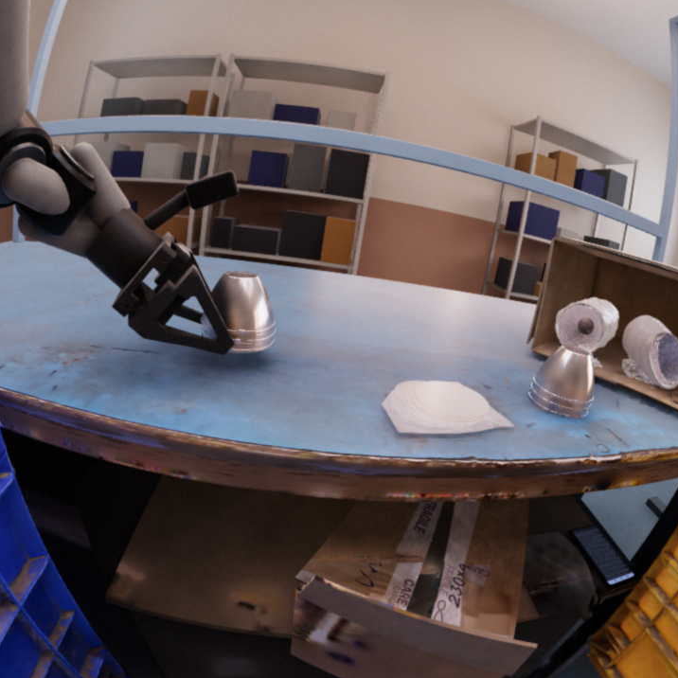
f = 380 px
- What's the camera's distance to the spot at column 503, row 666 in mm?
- It's 208 mm away.
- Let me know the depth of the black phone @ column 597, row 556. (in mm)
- Close to 490 mm.
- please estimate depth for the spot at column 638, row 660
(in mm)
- Around 293 mm.
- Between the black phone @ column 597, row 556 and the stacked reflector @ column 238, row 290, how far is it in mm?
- About 703 mm apart.
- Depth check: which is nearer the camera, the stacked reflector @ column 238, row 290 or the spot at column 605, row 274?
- Closer: the stacked reflector @ column 238, row 290
